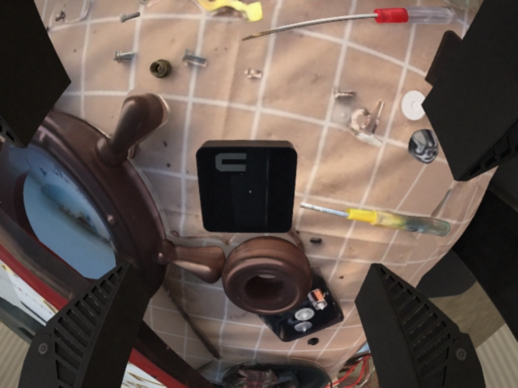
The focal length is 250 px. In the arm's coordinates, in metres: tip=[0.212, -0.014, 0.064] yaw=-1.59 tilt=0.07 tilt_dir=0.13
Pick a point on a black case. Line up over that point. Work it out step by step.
Black case: pixel (280, 205)
Where the gripper would land: (253, 207)
Error right in the image ≈ 0.017 m
Error up in the image ≈ -0.005 m
Image right, in the arm's axes = (cos(yaw), sin(yaw)) = (cos(-1.59), sin(-1.59)) = (-0.019, -1.000)
Image up, in the arm's axes = (-sin(yaw), cos(yaw)) = (1.000, -0.019)
Move = error right × image right + error up × image up = 0.017 × (-0.019, -1.000) + (-0.005) × (1.000, -0.019) = (-0.005, -0.017) m
New position = tip + move = (0.212, -0.014) + (-0.005, -0.017) = (0.207, -0.031) m
Length of the move = √((-0.005)² + (-0.017)²) = 0.018 m
Lined up to begin with (within 0.02 m)? 0.018 < 0.02, so yes
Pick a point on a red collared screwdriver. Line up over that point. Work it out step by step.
Red collared screwdriver: pixel (424, 10)
Where the gripper would land: (253, 207)
Error right in the image ≈ 0.098 m
Error up in the image ≈ 0.128 m
Image right, in the arm's axes = (cos(yaw), sin(yaw)) = (cos(-1.59), sin(-1.59)) = (-0.019, -1.000)
Image up, in the arm's axes = (-sin(yaw), cos(yaw)) = (1.000, -0.019)
Move = error right × image right + error up × image up = 0.098 × (-0.019, -1.000) + 0.128 × (1.000, -0.019) = (0.126, -0.100) m
New position = tip + move = (0.212, -0.014) + (0.126, -0.100) = (0.338, -0.114) m
Length of the move = √(0.126² + (-0.100)²) = 0.161 m
Lined up to begin with (within 0.02 m)? 0.161 ≥ 0.02, so no
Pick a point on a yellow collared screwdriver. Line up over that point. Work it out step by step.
Yellow collared screwdriver: pixel (392, 218)
Where the gripper would land: (253, 207)
Error right in the image ≈ 0.096 m
Error up in the image ≈ -0.009 m
Image right, in the arm's axes = (cos(yaw), sin(yaw)) = (cos(-1.59), sin(-1.59)) = (-0.019, -1.000)
Image up, in the arm's axes = (-sin(yaw), cos(yaw)) = (1.000, -0.019)
Move = error right × image right + error up × image up = 0.096 × (-0.019, -1.000) + (-0.009) × (1.000, -0.019) = (-0.011, -0.096) m
New position = tip + move = (0.212, -0.014) + (-0.011, -0.096) = (0.201, -0.110) m
Length of the move = √((-0.011)² + (-0.096)²) = 0.097 m
Lined up to begin with (within 0.02 m)? 0.097 ≥ 0.02, so no
